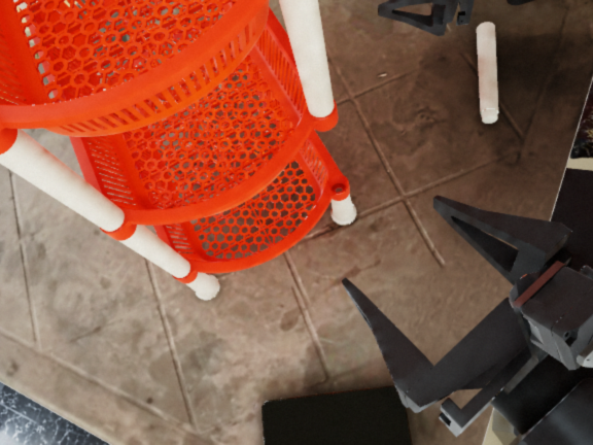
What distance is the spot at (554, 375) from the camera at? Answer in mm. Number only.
239
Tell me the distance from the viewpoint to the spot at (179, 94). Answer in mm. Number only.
312
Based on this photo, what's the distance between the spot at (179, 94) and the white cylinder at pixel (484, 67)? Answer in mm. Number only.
504
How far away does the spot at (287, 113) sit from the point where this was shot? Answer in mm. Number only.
503
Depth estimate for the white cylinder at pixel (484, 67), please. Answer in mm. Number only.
680
